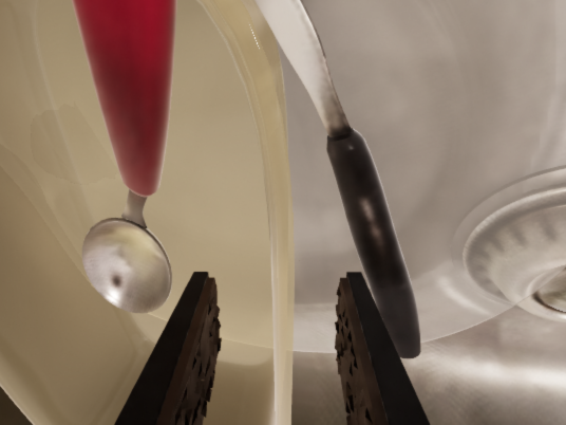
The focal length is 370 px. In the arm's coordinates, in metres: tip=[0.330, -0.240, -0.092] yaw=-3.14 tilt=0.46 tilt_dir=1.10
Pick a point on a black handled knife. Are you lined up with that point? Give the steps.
Black handled knife: pixel (364, 208)
Where the gripper would land: (283, 289)
Error right in the image ≈ 0.019 m
Error up in the image ≈ 0.026 m
Image right, in the arm's axes = (cos(yaw), sin(yaw)) = (cos(-3.14), sin(-3.14)) = (-1.000, -0.002)
Image up, in the arm's axes = (-sin(yaw), cos(yaw)) = (0.002, -1.000)
Move = error right · image right + error up · image up = 0.019 · (-1.000, -0.002) + 0.026 · (0.002, -1.000) = (-0.019, -0.026) m
Goal = tip + move = (0.330, -0.240) + (-0.019, -0.026) = (0.311, -0.266) m
Distance to move = √((-0.019)² + (-0.026)²) = 0.032 m
Lined up (within 0.02 m)? 0.032 ≥ 0.02, so no
